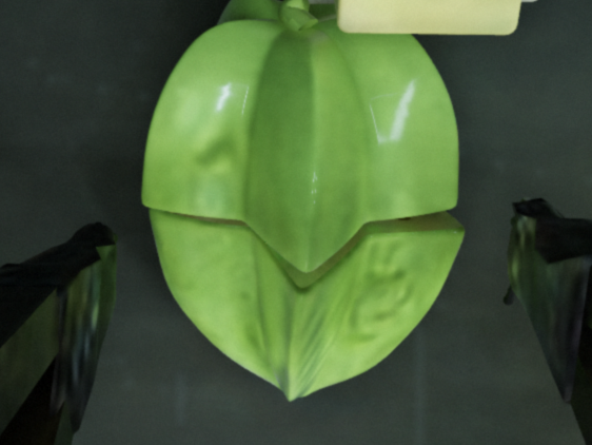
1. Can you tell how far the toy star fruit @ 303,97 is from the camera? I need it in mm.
135mm
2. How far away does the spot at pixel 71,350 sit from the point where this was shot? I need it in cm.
13.0cm
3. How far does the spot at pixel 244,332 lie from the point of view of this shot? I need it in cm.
17.7cm
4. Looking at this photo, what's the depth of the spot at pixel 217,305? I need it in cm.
17.2cm
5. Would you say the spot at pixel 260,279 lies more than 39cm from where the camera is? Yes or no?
no
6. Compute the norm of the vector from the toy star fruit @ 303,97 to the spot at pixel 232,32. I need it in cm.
1.6cm
